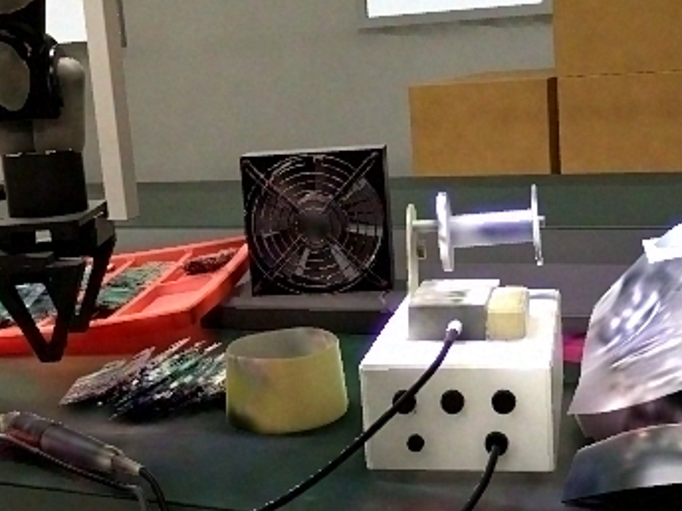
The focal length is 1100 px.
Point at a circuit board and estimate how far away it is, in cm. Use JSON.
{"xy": [92, 387], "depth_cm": 80.4}
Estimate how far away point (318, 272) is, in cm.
100.5
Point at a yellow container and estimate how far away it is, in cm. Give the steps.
Position in the image: (294, 385)
Endpoints: (226, 387), (342, 374)
Apparent size = sqrt((342 - 226)^2 + (387 - 374)^2) = 117 px
Actual size: about 7.7 cm
Depth = focal length * actual size / apparent size = 1100 * 7.7 / 117 = 72.4 cm
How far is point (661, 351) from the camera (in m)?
0.627
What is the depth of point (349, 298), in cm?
96.3
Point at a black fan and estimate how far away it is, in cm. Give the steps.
Position in the image: (296, 195)
Endpoints: (313, 148), (322, 294)
Apparent size = sqrt((322 - 313)^2 + (294 - 148)^2) = 146 px
Actual size: about 13.2 cm
Depth = focal length * actual size / apparent size = 1100 * 13.2 / 146 = 99.5 cm
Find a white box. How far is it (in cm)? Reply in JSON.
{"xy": [472, 389], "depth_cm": 60.0}
